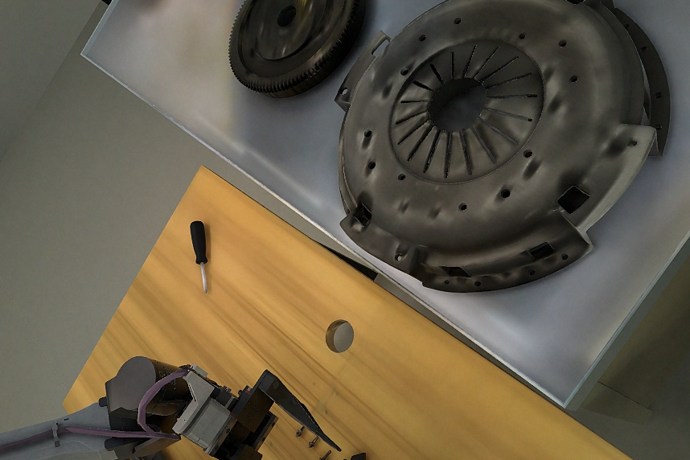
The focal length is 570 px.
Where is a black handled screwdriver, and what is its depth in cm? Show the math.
Location: (199, 248)
Edge pixels: (196, 220), (205, 293)
Apparent size = √((205 - 196)² + (293 - 220)²) = 74 px
Actual size ≈ 15.0 cm
Depth = focal length × actual size / apparent size = 570 × 15.0 / 74 = 115.5 cm
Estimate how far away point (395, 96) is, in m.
0.786
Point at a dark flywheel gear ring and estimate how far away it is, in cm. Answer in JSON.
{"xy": [310, 39], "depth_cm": 96.4}
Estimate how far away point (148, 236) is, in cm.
242.6
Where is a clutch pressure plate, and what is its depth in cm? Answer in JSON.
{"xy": [574, 148], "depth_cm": 62.4}
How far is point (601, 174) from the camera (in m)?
0.610
